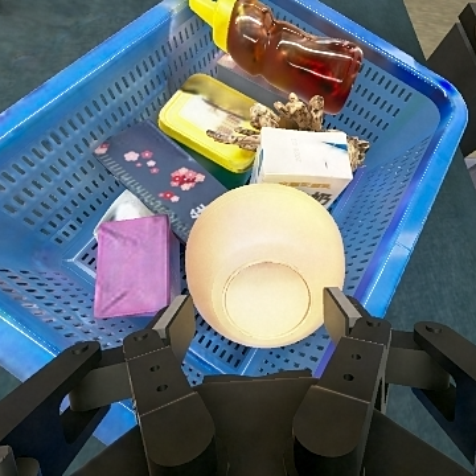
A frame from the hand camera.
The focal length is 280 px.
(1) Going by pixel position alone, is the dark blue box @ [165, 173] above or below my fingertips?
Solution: Above
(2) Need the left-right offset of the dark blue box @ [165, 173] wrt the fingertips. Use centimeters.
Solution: Left 7.5 cm
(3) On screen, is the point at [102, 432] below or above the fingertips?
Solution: Below
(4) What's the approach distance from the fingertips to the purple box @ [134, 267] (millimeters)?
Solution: 48 mm
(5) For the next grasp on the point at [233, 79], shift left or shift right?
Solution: Left
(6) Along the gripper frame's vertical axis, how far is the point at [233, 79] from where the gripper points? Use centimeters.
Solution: Up 16.8 cm
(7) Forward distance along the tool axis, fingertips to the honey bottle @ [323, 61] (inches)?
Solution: 4.0 in
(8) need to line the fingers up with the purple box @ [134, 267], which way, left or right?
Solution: Left
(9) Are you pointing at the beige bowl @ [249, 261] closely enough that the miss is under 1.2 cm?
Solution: No
